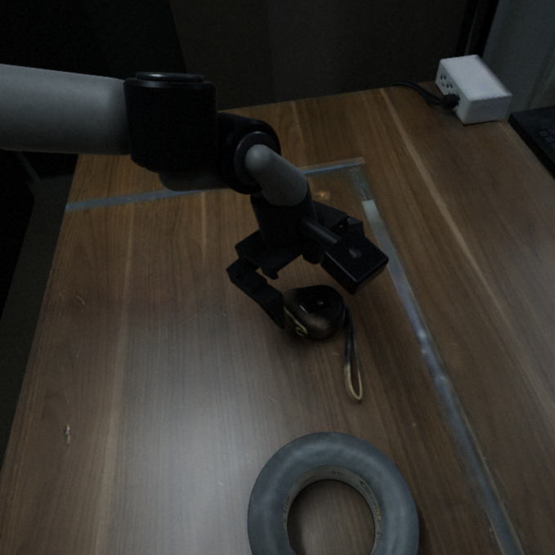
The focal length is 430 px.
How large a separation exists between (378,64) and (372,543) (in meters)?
1.991

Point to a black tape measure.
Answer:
(306, 306)

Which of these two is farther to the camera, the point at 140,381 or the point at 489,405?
the point at 140,381

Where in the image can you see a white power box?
[476, 96]

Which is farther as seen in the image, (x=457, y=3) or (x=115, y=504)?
(x=457, y=3)

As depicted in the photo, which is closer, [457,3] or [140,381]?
[140,381]

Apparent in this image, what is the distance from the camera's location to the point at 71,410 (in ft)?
1.555

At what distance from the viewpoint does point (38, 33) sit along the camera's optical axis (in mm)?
1699

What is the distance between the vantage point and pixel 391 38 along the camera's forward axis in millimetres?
1862

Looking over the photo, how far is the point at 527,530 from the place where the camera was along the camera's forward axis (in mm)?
368

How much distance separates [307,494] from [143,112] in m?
0.351

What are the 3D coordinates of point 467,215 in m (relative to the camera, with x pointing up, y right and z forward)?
(0.086, 0.265, 0.608)

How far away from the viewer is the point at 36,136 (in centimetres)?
31.9

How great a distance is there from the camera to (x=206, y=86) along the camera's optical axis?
29.7 cm

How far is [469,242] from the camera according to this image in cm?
57.7

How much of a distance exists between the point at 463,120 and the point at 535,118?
0.212 metres

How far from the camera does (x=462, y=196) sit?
632 millimetres

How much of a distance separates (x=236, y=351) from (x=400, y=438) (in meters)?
0.202

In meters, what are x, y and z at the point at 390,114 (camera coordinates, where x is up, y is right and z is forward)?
(0.287, 0.199, 0.775)
